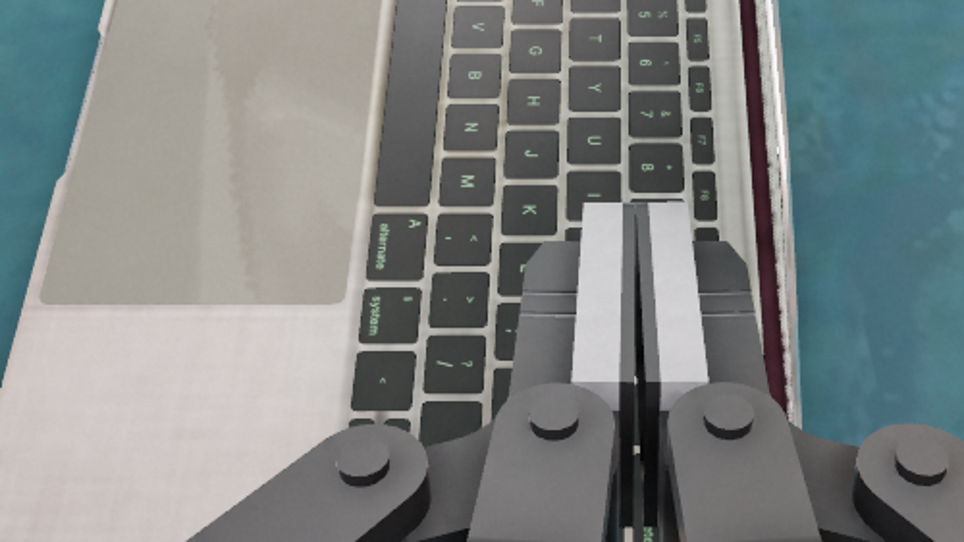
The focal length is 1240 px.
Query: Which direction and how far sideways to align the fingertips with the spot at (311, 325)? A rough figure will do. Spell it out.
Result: three inches to the left
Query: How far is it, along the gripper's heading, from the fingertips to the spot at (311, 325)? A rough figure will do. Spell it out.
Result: five inches
